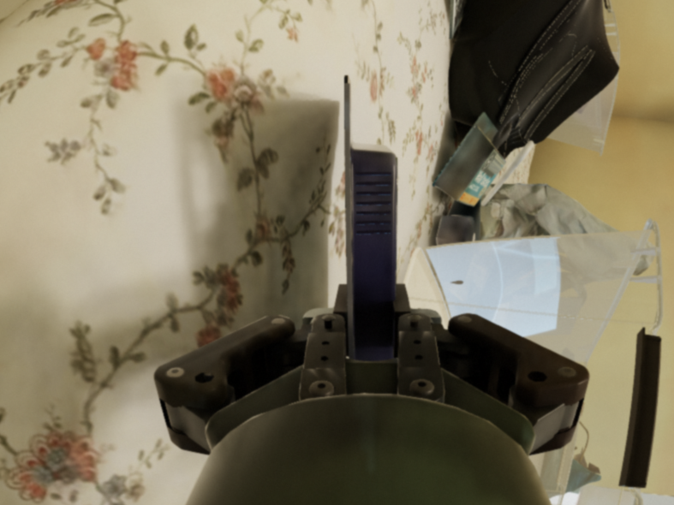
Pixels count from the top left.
i need the depth for the teal package at (471,185)
A. 19 inches
B. 35 inches
Answer:
A
Checking: how far is point (372,265) from my camera right now?
A. 31 inches
B. 7 inches
C. 15 inches
D. 3 inches
Answer:
B
Is the camera more than 43 inches away from the black bag at (520,68)?
A. No
B. Yes
Answer:
A
What is the Euclidean distance between the teal package at (471,185) and the black bag at (520,68)?
A. 12 inches
B. 21 inches
C. 7 inches
Answer:
C
How far does point (249,7) lie from the point of view of this shot?
A. 34 inches
B. 3 inches
C. 16 inches
D. 7 inches
Answer:
D
Need depth of point (79,47) from the camera.
A. 10 inches
B. 5 inches
Answer:
B
Distance of point (7,168) relative to point (395,191) in inches? Round it.
Answer:
6 inches
